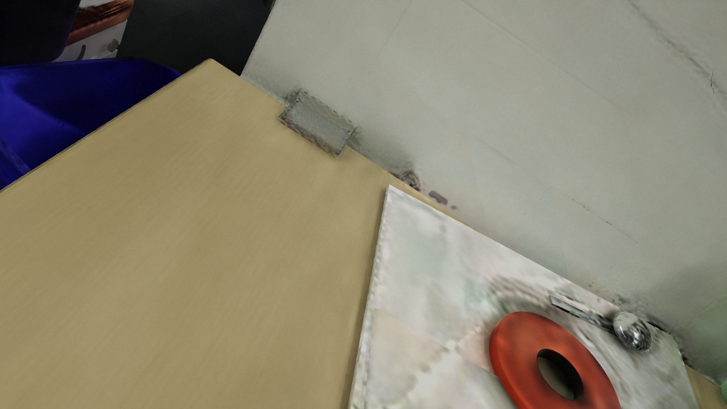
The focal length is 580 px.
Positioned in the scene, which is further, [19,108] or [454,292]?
[19,108]

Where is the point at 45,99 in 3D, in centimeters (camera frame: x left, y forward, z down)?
(37.7, 68.3, -12.4)

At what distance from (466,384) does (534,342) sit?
2.94 inches

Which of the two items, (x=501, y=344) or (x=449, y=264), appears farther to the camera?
(x=449, y=264)

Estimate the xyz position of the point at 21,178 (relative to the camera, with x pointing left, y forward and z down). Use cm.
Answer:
(16.4, 27.7, -1.2)

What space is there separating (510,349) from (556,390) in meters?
0.043

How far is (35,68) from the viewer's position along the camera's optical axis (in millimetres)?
645

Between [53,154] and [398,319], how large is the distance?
2.004 ft

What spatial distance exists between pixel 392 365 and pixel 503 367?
78mm

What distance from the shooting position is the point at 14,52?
1.925ft

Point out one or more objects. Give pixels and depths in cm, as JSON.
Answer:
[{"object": "red ring", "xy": [551, 342], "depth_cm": 38.4}]

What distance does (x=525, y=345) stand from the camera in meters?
0.367

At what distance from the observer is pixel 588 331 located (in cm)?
43.8

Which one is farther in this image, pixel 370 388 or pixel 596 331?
pixel 596 331

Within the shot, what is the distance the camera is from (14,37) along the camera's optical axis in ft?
1.881

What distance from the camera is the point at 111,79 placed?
0.745 meters

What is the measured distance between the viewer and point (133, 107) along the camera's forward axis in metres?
0.358

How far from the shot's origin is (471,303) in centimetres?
38.4
